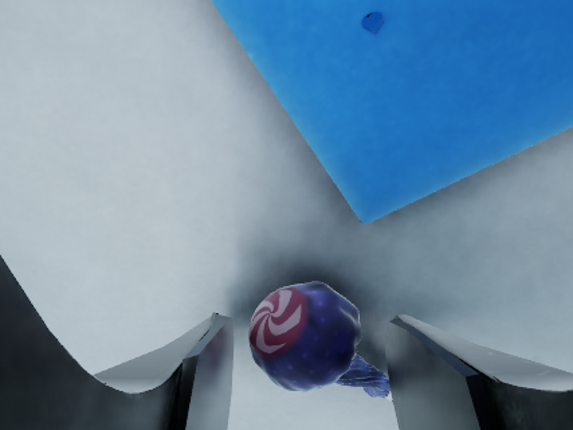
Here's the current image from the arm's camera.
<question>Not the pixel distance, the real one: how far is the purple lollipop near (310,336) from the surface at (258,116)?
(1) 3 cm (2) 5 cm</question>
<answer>2</answer>
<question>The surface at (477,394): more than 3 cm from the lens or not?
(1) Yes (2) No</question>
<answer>1</answer>
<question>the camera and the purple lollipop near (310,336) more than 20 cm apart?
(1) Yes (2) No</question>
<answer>2</answer>
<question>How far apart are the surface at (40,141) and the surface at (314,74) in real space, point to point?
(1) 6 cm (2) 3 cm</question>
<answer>1</answer>
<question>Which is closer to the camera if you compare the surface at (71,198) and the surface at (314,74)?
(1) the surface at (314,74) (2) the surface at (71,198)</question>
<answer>1</answer>
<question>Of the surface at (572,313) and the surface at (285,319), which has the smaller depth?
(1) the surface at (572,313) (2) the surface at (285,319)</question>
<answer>2</answer>
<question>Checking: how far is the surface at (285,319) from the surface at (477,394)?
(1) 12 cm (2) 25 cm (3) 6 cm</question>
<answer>3</answer>
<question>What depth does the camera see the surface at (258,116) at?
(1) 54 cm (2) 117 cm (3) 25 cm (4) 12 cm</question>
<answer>4</answer>
